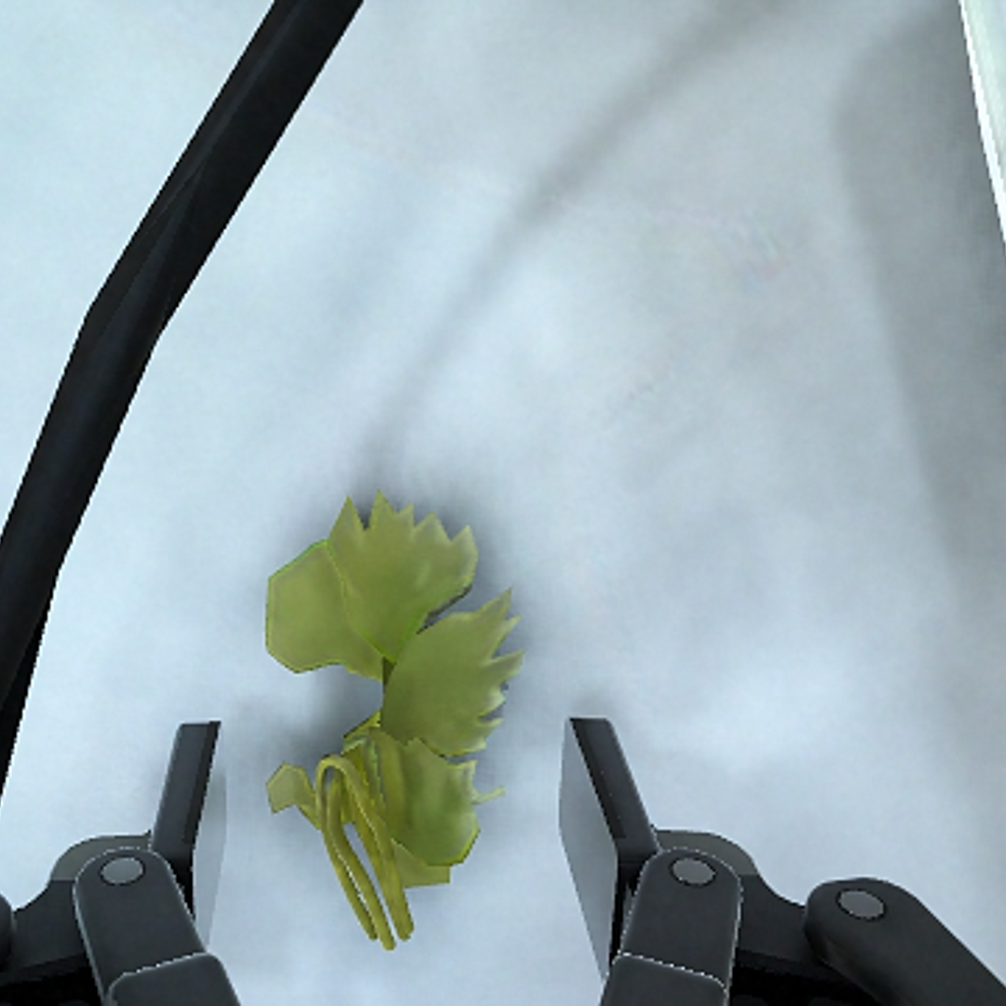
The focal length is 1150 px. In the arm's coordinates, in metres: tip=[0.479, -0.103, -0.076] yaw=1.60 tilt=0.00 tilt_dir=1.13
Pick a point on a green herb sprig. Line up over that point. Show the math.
Green herb sprig: pixel (373, 624)
Where the gripper would land: (391, 739)
Gap right in the picture: about -0.003 m
Gap up in the picture: about 0.019 m
Picture right, in the arm's axes = (cos(yaw), sin(yaw)) = (cos(1.60), sin(1.60)) = (-0.029, 1.000)
Picture up, in the arm's axes = (-sin(yaw), cos(yaw)) = (-1.000, -0.029)
Move = gap right * picture right + gap up * picture up = -0.003 * (-0.029, 1.000) + 0.019 * (-1.000, -0.029) = (-0.019, -0.004) m
Goal = tip + move = (0.479, -0.103) + (-0.019, -0.004) = (0.460, -0.107) m
Length of the move = sqrt((-0.019)^2 + (-0.004)^2) = 0.019 m
Lined up already (within 0.02 m)? 0.019 < 0.02, so yes
